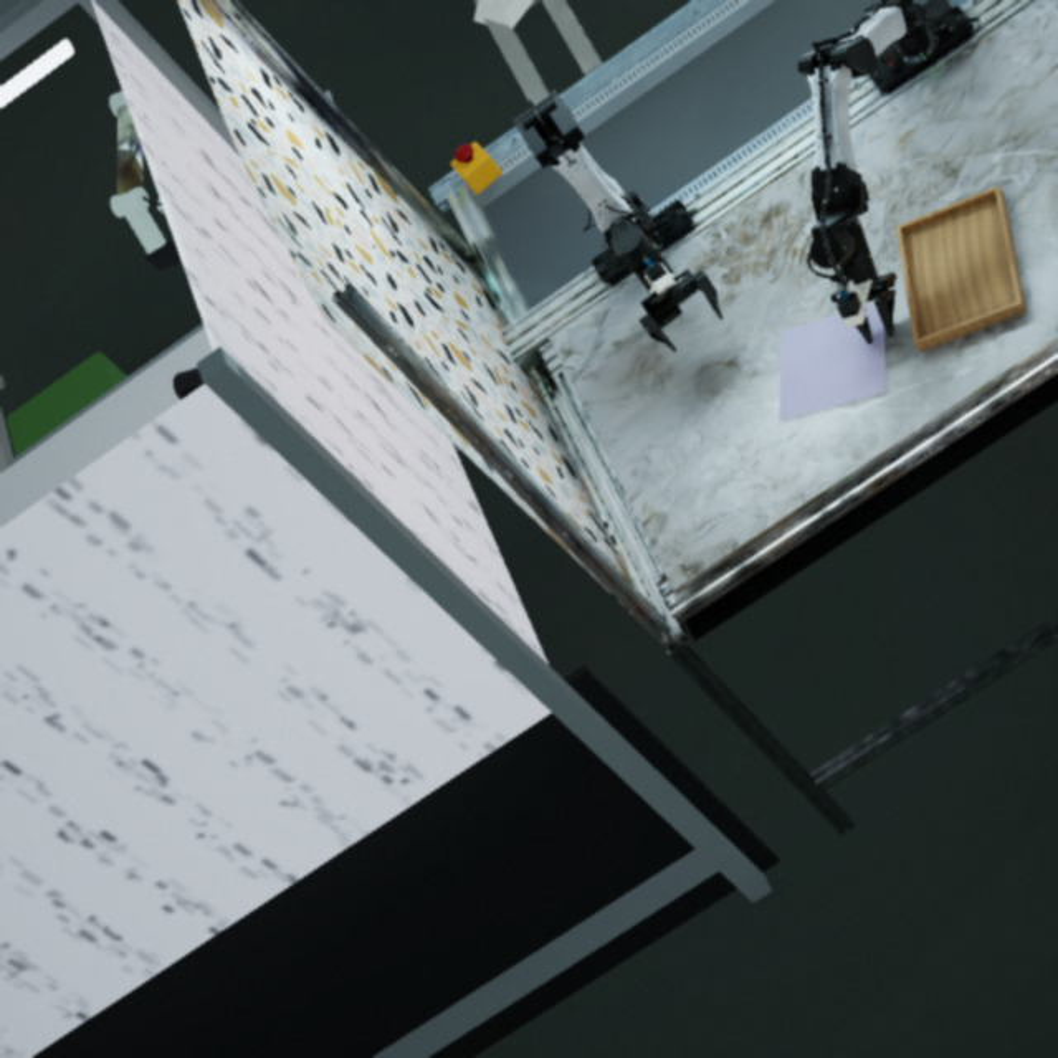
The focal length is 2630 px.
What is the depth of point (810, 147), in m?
4.783
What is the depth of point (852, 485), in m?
4.316
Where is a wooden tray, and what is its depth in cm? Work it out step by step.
Location: (981, 321)
Edge pixels: (921, 345), (1024, 305)
Span in pixels = √((1024 − 921)² + (345 − 305)²) = 110 px
Real span ≈ 18.2 cm
Depth = focal length × real span ÷ span in pixels = 2630 × 18.2 ÷ 110 = 435.1 cm
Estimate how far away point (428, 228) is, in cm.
496.8
